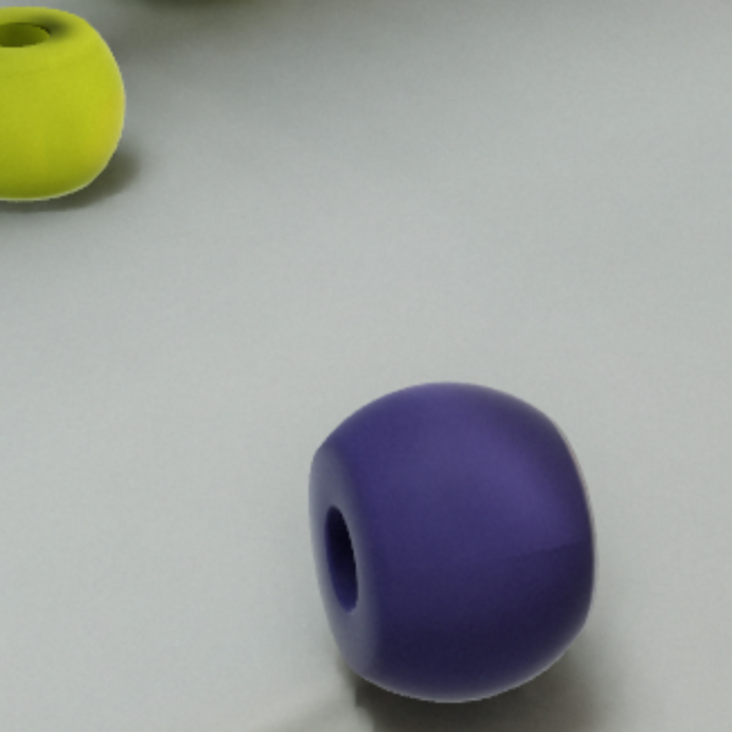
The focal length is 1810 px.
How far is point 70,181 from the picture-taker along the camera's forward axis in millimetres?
251

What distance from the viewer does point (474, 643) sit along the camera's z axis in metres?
0.15

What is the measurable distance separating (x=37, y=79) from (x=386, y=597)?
0.387ft

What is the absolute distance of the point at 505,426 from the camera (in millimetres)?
153

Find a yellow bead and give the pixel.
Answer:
(41,64)

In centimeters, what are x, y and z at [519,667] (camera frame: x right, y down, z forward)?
(1.3, 2.6, 15.3)

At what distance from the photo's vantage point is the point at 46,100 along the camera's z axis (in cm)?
24.2

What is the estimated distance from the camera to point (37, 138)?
0.799 feet

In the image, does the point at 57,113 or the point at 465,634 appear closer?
the point at 465,634

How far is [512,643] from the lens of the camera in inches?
5.93

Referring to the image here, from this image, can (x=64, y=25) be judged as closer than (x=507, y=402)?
No

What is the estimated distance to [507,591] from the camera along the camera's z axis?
0.487 ft

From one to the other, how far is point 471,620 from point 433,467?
0.01 m

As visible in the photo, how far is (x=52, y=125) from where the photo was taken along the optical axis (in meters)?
0.24

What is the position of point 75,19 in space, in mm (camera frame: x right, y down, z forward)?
(-40, -48, 255)
